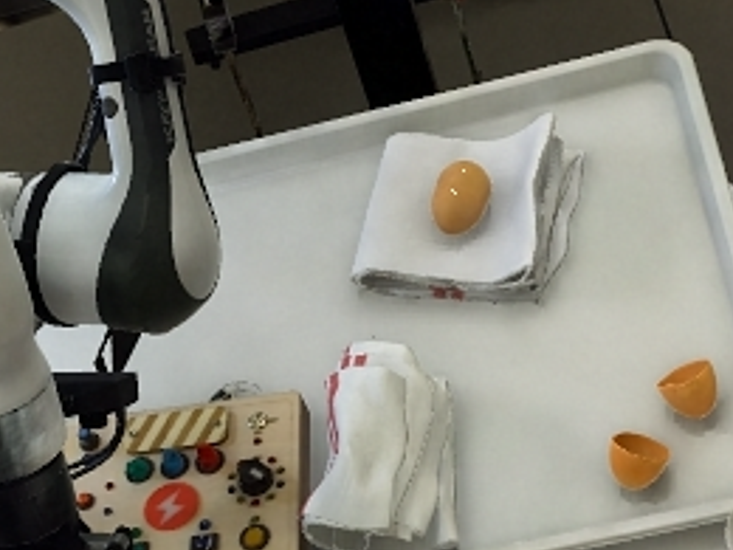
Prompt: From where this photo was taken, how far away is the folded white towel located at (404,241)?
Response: about 5.1 feet

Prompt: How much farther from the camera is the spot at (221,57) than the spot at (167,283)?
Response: about 5.1 feet

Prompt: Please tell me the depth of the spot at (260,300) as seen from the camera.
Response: about 5.3 feet

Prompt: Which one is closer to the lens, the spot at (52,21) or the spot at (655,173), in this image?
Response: the spot at (655,173)

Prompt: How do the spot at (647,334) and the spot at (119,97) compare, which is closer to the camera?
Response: the spot at (119,97)

